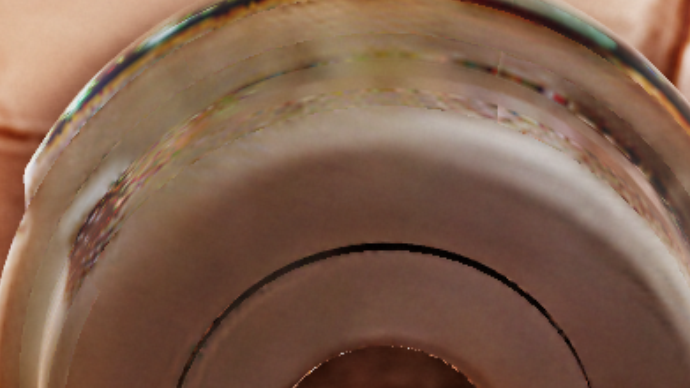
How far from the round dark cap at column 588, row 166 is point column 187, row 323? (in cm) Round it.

4

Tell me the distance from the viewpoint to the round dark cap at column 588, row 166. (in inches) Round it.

6

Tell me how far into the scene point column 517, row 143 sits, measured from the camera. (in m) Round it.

0.14

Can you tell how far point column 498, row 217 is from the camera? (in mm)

142

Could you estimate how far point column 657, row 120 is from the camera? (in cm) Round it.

16

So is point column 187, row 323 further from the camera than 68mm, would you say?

yes

